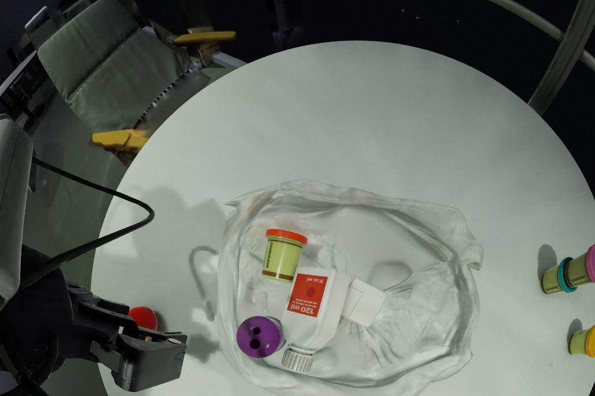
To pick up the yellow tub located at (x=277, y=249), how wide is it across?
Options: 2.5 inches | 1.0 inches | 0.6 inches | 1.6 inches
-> 1.6 inches
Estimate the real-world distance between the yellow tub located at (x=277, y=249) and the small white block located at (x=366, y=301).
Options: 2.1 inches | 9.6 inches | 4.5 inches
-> 4.5 inches
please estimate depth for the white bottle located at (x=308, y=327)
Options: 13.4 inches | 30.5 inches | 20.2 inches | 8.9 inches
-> 8.9 inches
